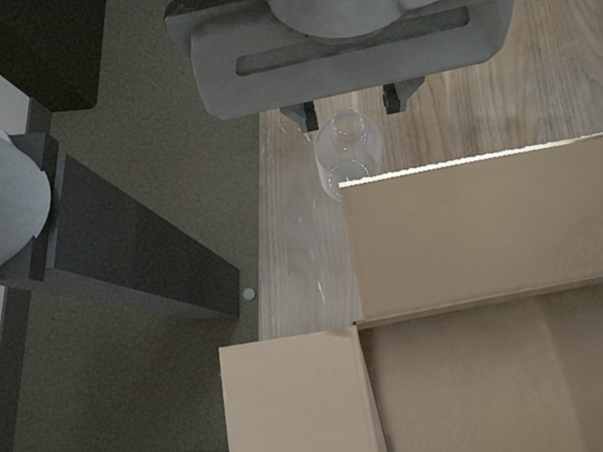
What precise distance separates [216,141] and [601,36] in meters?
1.167

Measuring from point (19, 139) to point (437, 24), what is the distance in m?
0.487

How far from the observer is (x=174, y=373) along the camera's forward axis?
1341 millimetres

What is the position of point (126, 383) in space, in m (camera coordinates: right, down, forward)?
(-0.504, 0.453, 1.349)

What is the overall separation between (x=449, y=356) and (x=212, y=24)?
1.171ft

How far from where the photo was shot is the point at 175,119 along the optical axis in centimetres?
155.1

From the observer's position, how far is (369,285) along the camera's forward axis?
326mm

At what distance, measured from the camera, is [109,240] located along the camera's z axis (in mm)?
650

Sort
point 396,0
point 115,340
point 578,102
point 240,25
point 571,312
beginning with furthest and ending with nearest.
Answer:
point 115,340 → point 578,102 → point 571,312 → point 240,25 → point 396,0

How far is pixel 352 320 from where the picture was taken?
473 mm

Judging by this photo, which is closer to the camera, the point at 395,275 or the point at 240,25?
the point at 240,25

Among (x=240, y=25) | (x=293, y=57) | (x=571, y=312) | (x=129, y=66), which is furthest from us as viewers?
(x=129, y=66)

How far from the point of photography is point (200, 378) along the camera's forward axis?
1.329 meters

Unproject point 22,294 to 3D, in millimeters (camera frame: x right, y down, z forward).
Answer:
(-840, 206, 1413)

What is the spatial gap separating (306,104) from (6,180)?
0.328 m

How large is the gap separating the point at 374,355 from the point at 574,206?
0.756ft

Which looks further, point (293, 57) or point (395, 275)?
point (395, 275)

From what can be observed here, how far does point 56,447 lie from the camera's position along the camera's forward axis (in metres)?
1.326

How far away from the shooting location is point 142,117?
5.140 ft

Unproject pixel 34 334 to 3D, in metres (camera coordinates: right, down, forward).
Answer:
(-0.806, 0.328, 1.417)

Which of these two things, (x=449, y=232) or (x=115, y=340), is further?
(x=115, y=340)

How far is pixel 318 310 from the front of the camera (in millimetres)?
479

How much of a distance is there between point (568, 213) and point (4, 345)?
1.481m
